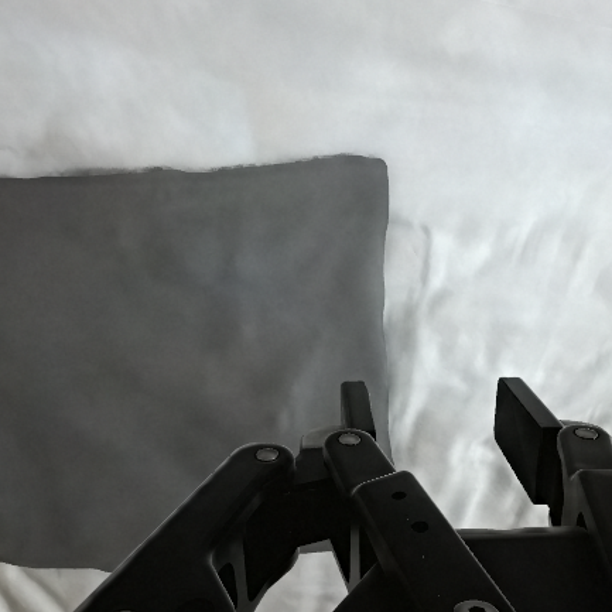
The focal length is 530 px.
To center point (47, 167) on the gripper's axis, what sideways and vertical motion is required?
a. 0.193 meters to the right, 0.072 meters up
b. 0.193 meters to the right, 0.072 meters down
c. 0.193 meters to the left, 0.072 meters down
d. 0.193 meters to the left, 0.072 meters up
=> d
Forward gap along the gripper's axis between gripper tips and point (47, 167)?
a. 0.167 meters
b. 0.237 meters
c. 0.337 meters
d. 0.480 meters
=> a
